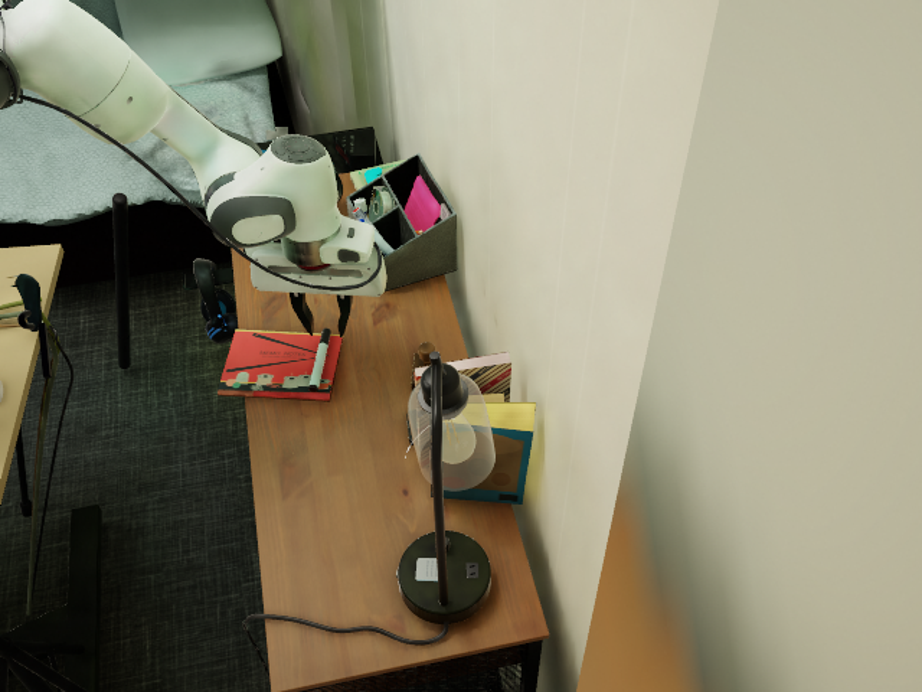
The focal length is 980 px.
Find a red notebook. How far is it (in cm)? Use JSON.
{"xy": [252, 374], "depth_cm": 154.8}
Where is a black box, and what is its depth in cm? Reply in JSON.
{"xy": [363, 144], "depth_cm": 233.7}
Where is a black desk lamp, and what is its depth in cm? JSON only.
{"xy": [450, 433], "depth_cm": 108.5}
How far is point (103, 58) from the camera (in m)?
1.083
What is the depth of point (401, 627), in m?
1.277
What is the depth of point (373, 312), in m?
1.649
